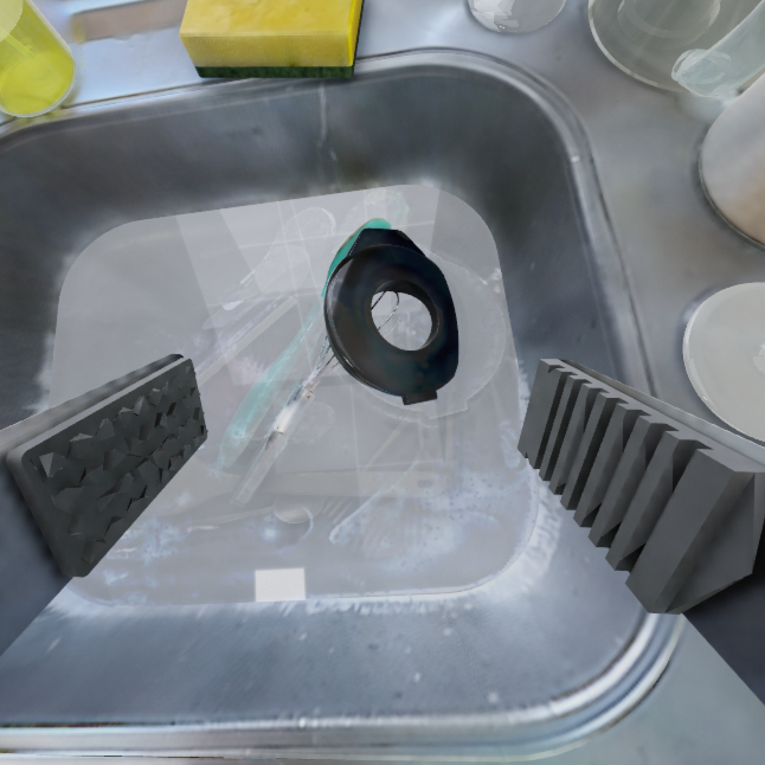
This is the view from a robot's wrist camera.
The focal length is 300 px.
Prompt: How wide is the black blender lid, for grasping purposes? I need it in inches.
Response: 4.6in

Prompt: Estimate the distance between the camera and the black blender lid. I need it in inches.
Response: 8.3in

